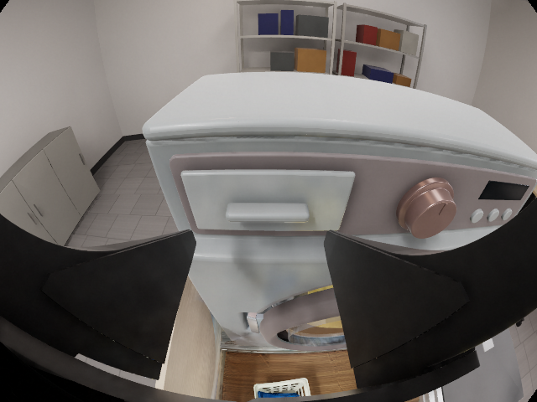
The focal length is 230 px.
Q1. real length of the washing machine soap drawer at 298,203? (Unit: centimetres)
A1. 9.9 centimetres

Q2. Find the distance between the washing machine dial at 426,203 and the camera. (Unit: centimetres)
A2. 11.9 centimetres

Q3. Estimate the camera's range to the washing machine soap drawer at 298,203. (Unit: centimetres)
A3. 13.5 centimetres

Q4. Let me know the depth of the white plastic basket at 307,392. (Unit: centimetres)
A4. 30.5 centimetres

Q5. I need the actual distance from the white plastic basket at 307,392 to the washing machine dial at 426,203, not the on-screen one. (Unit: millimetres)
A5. 397 millimetres

